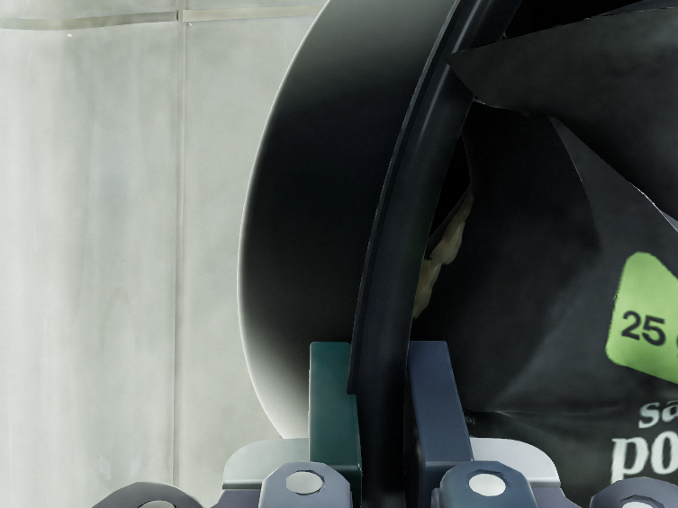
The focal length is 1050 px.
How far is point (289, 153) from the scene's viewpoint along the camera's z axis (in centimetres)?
18.8

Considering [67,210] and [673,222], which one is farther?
[67,210]

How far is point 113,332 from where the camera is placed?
0.27 m

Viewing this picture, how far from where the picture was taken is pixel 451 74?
0.499 ft

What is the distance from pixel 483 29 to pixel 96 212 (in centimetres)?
12.9

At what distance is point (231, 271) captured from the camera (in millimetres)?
310

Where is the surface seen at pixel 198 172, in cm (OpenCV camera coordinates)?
(-3.9, -2.3, 28.8)

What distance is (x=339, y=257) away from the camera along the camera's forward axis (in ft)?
0.57

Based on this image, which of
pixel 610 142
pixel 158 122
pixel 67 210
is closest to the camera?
pixel 610 142

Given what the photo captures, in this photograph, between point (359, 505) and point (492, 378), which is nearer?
point (359, 505)

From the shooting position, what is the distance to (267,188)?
7.56 inches

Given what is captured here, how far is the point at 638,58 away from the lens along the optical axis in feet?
0.52

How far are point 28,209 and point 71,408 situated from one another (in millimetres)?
53

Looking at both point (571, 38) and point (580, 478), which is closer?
point (571, 38)

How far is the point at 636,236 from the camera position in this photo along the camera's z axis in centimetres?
16.7

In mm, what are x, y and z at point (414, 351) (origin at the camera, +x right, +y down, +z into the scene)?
(12, 16, 171)

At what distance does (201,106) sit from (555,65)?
0.15 m

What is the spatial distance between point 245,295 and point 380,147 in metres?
0.05

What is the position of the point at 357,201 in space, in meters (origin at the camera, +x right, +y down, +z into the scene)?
(0.003, -0.009, 0.171)

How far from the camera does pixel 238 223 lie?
0.31 m

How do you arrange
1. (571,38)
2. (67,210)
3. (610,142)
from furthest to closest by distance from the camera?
(67,210), (610,142), (571,38)

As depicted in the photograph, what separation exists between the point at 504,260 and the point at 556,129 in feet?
0.09
